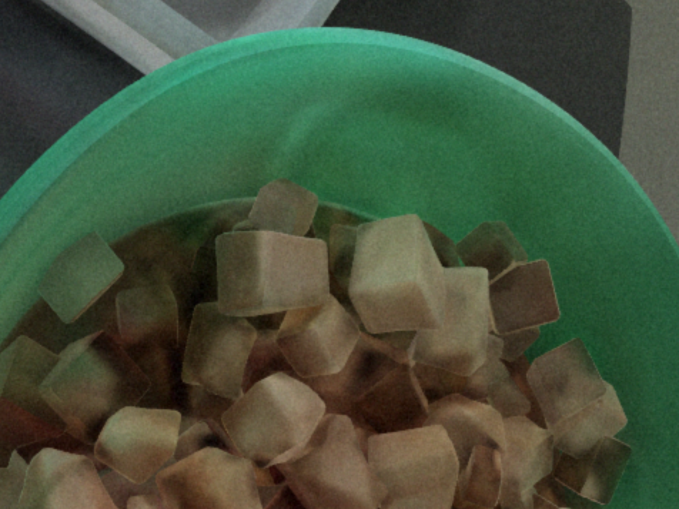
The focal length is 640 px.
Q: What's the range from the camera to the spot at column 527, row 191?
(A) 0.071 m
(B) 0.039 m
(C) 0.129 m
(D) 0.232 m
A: (D)
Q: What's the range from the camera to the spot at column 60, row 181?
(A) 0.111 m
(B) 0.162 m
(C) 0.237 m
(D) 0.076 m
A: (A)
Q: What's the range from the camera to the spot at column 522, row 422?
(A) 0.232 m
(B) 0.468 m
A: (A)
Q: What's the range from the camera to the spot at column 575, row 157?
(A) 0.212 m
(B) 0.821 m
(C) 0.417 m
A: (A)
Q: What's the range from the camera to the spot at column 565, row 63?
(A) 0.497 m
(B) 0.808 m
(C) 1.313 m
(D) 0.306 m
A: (A)
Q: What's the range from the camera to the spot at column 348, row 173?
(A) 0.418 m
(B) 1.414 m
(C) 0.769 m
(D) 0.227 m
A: (D)
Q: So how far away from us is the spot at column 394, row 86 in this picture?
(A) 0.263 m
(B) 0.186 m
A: (B)
